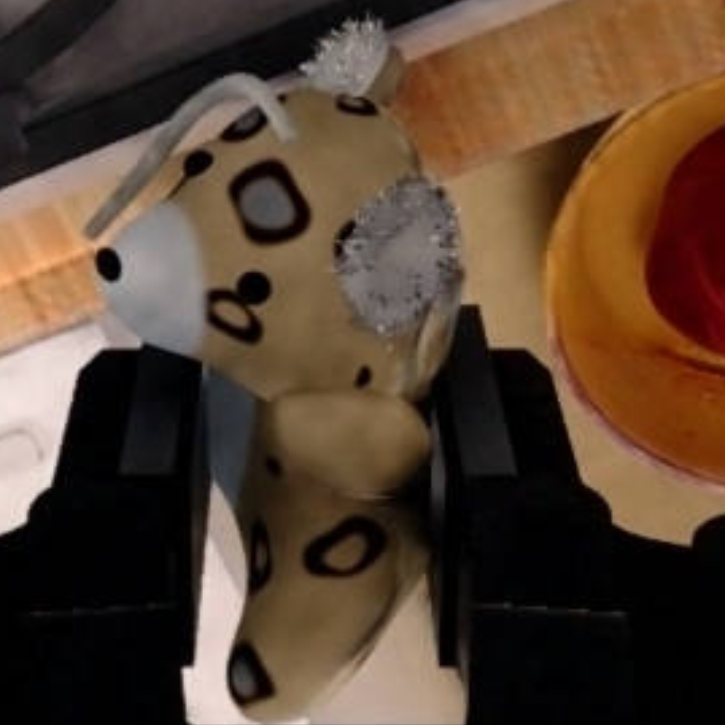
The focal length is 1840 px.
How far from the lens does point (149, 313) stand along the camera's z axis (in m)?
0.17

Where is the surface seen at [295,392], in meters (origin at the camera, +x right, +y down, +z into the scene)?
(-0.007, 0.003, 0.178)

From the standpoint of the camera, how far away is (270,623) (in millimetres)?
188

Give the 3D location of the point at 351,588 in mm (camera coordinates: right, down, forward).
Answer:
(-1, 22, 186)

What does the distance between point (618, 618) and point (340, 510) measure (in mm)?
46

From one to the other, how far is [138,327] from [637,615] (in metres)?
0.05

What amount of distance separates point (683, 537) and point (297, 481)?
0.21 m

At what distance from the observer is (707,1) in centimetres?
24.0

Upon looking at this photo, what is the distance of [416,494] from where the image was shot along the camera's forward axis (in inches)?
7.34

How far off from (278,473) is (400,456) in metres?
0.02

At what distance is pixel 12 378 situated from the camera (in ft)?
0.88

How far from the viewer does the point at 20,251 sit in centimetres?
25.8

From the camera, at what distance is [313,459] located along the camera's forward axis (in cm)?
17.7

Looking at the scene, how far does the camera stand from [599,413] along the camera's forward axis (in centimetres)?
33.2

